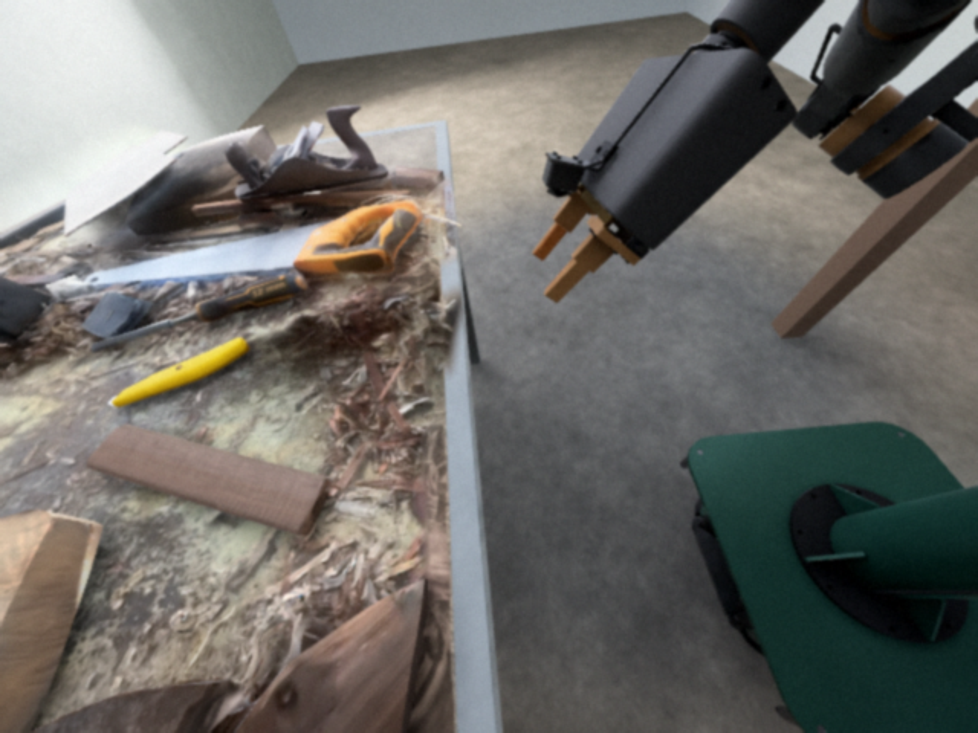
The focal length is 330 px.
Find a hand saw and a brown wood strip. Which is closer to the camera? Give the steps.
Hand saw: at (310, 240), depth ≈ 47.1 cm
Brown wood strip: at (225, 481), depth ≈ 29.7 cm
Depths: 29.7 < 47.1
Answer: brown wood strip
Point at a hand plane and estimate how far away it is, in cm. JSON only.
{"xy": [307, 168], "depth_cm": 52.3}
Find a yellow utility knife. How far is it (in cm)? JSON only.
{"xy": [234, 350], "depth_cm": 39.1}
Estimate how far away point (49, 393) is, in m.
0.399
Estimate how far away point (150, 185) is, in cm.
59.1
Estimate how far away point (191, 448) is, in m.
0.319
